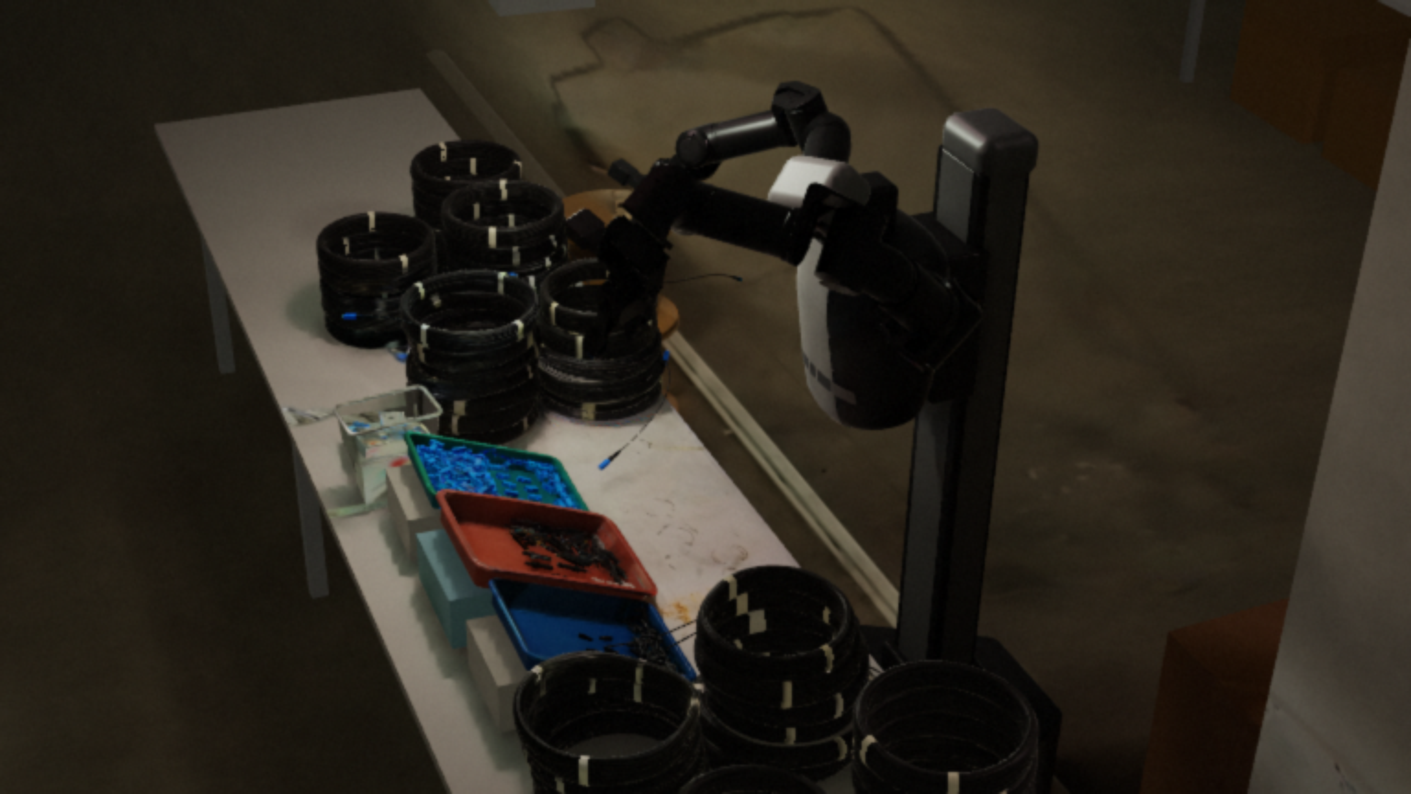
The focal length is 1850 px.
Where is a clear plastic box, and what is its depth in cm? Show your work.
Position in the image: (370, 440)
Endpoints: (341, 436), (442, 411)
Apparent size = sqrt((442 - 341)^2 + (436 - 411)^2) = 104 px
Physical size ≈ 19.1 cm
Depth = focal length * physical size / apparent size = 1850 * 19.1 / 104 = 339.8 cm
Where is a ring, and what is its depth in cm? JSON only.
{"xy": [581, 271], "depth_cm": 379.0}
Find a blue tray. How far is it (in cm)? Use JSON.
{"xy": [535, 638], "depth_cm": 296.0}
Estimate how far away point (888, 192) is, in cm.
297.2
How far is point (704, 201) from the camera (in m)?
2.64
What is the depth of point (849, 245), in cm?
262.1
